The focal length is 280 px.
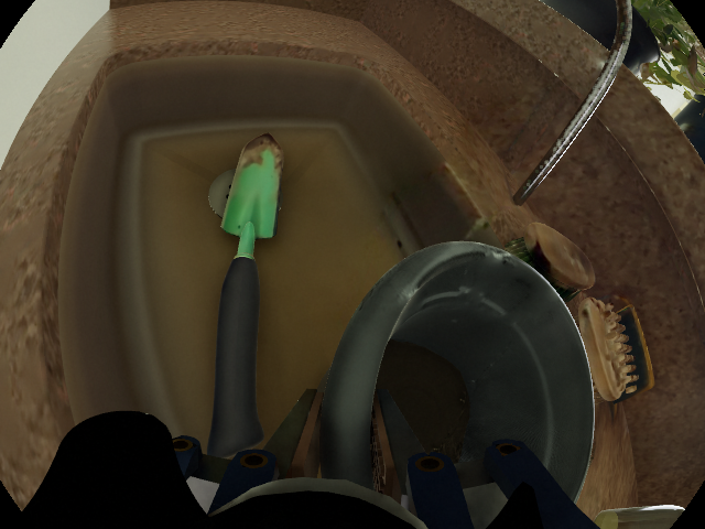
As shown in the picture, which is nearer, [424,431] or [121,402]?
[121,402]

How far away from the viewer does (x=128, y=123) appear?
9.91 inches

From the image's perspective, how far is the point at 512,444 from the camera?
0.158 ft

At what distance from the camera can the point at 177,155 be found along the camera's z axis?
0.910ft

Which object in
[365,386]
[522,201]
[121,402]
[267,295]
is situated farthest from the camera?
[522,201]

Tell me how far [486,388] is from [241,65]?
44.9cm

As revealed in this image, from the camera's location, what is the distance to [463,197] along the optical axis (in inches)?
11.58

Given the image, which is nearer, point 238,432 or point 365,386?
point 365,386

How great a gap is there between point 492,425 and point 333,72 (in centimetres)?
46.8

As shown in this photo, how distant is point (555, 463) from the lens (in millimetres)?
129

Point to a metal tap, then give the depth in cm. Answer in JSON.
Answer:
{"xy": [531, 185], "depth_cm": 26.1}

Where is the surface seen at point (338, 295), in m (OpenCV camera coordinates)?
(-0.014, 0.031, 0.279)

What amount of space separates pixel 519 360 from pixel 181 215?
0.34 meters

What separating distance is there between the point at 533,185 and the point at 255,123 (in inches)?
14.27

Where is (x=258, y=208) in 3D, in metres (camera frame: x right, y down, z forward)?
(-0.096, -0.057, 0.276)

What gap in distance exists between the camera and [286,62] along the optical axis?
303 mm

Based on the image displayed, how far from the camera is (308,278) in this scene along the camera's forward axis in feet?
0.90

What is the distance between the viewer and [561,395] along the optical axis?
0.16m

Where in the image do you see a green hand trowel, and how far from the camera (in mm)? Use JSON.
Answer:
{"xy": [240, 344], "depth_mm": 183}
